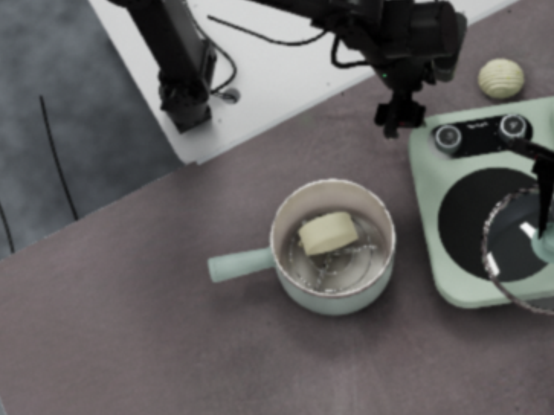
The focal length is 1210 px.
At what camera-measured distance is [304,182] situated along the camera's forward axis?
1642 mm

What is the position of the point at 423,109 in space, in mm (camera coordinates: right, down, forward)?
(176, -119, 1467)

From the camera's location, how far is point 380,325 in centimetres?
156.3

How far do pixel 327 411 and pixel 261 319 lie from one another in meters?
0.145

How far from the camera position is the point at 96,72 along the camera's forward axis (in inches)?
101.99

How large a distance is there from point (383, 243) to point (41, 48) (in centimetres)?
128.2

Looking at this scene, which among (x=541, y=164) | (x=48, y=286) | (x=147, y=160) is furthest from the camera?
(x=147, y=160)

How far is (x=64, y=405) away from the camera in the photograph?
5.094 feet

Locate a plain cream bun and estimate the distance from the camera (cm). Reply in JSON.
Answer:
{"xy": [316, 231], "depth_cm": 153.7}

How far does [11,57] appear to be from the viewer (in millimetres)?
2620

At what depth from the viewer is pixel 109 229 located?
163.6 centimetres

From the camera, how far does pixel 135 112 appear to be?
8.364ft

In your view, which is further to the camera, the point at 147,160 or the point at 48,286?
the point at 147,160

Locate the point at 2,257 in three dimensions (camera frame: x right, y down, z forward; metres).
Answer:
(-0.562, 0.102, 2.451)

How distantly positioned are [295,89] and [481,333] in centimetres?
42.4

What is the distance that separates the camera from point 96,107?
100.77 inches

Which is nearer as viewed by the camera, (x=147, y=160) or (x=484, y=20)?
(x=484, y=20)

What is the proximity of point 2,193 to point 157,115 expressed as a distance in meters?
0.910
